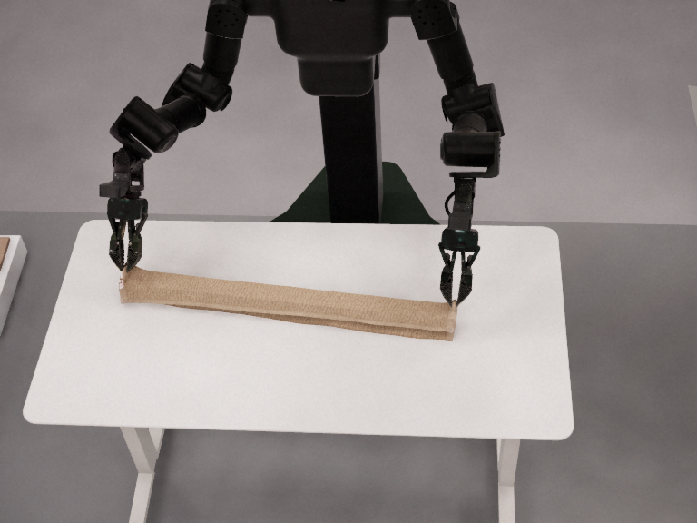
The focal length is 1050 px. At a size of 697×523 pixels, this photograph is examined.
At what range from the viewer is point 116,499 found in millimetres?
3019

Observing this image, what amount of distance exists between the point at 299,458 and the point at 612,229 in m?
1.35

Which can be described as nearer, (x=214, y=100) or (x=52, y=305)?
(x=214, y=100)

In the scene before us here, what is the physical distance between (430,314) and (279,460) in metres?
0.94

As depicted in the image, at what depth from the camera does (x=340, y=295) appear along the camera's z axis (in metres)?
2.40

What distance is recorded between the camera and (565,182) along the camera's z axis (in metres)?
3.74

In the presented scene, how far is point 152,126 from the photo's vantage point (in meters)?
2.36

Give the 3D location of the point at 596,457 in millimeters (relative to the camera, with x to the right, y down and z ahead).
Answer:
(719, 567, 3033)

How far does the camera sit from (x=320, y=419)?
88.30 inches

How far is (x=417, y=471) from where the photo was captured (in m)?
3.03

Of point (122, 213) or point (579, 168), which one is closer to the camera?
point (122, 213)

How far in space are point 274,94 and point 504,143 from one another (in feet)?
3.04

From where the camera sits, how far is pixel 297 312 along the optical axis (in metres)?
2.40

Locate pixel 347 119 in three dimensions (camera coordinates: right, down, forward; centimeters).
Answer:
(-0.4, -38.6, 284.4)

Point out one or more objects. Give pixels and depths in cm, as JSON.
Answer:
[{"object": "long brown towel", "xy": [302, 309], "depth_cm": 239.7}]

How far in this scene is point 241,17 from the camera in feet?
7.66

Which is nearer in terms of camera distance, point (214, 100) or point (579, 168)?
point (214, 100)

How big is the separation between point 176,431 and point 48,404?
88.8 cm
